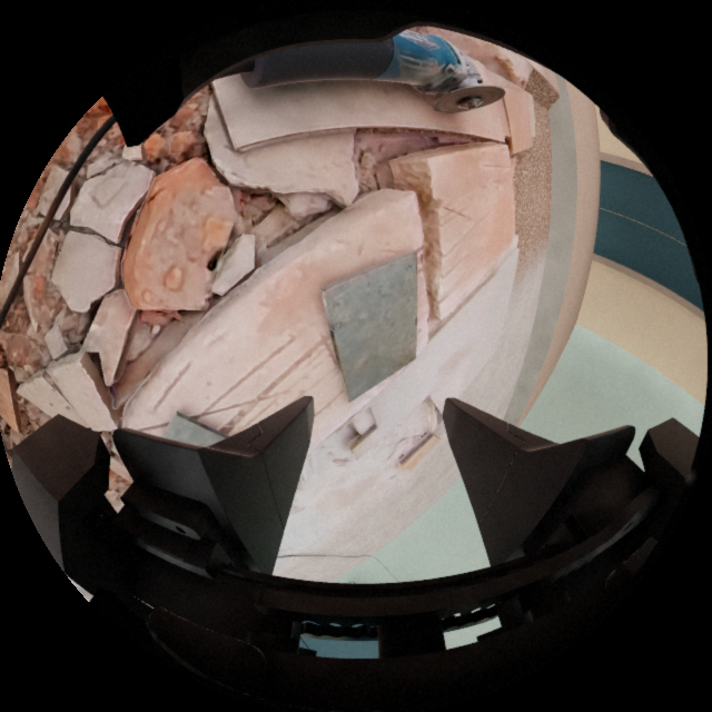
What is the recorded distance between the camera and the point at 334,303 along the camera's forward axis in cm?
19.4

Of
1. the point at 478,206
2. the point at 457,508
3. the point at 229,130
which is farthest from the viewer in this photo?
the point at 457,508

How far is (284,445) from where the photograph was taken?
71 mm

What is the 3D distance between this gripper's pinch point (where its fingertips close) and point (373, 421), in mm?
316

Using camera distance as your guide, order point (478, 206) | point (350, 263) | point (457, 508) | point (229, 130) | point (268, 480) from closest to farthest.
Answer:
point (268, 480), point (229, 130), point (350, 263), point (478, 206), point (457, 508)

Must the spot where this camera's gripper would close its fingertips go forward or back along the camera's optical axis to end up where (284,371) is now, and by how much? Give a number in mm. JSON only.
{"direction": "forward", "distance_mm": 94}

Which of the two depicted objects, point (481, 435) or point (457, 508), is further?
point (457, 508)

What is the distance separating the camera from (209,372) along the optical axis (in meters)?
0.16

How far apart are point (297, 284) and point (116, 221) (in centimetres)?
15.4

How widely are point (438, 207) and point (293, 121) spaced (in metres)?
0.17

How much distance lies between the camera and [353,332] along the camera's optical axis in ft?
0.72

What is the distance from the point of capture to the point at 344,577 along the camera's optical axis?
114.4cm

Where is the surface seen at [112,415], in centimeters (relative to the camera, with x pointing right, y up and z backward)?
(-19.7, -4.8, -13.1)

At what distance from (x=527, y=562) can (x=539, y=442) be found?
0.04 metres

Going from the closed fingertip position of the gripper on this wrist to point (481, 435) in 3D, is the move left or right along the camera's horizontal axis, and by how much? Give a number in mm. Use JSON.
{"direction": "right", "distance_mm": 32}

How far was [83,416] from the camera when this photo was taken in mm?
121

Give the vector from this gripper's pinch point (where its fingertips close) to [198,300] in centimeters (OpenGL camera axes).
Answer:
(-11.9, 6.1, -3.7)

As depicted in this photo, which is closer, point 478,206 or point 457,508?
point 478,206

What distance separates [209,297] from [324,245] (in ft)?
0.31

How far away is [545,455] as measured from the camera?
45 millimetres

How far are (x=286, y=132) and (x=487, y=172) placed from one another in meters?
0.27

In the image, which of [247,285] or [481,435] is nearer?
[481,435]

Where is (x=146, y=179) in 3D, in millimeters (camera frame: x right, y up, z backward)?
(-152, 128, -103)

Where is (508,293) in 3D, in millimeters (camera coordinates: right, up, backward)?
(374, 154, -521)

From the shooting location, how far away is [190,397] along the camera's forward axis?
158mm

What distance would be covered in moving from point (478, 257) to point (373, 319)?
20.1 centimetres

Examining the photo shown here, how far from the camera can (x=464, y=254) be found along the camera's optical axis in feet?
0.91
